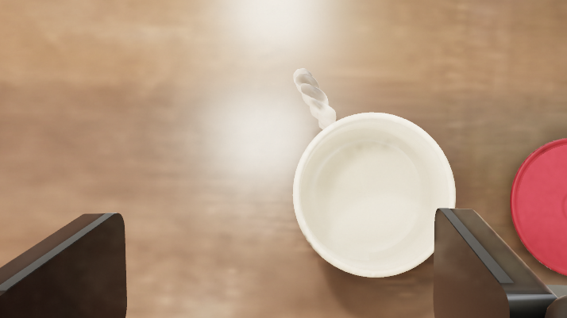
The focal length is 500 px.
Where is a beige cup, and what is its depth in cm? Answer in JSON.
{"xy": [366, 198], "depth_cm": 32.4}
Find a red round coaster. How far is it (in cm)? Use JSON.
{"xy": [562, 192], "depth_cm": 32.4}
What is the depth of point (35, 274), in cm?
6.4
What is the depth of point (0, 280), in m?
0.062
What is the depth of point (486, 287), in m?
0.063
